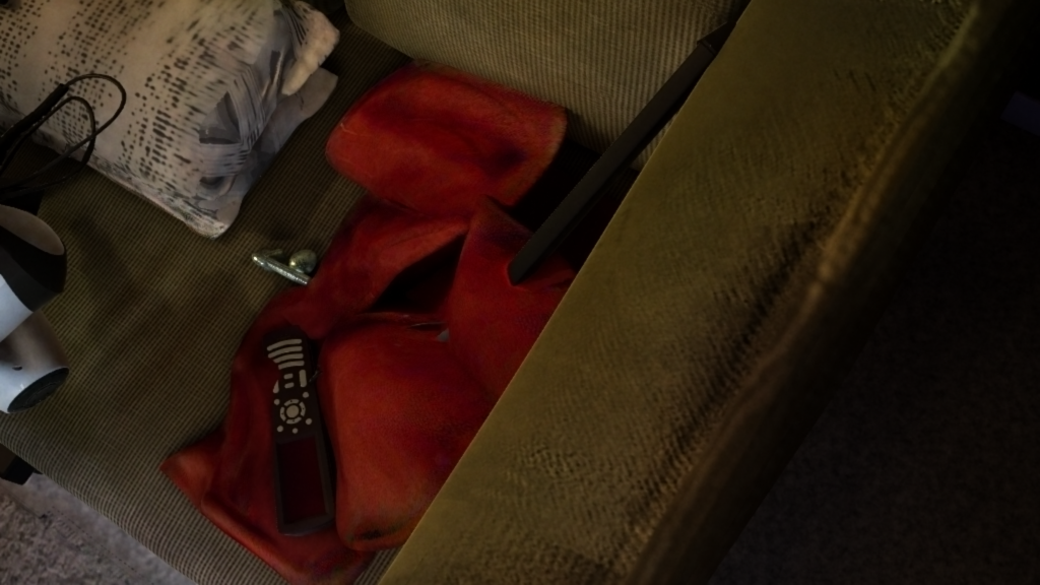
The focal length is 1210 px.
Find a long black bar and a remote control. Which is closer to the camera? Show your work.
Long black bar: pixel (706, 47), depth ≈ 101.7 cm
Remote control: pixel (302, 492), depth ≈ 120.8 cm
Comparison: 101.7 < 120.8
Answer: long black bar
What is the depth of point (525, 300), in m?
1.137
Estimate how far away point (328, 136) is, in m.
1.423
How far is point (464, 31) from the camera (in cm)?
124.9
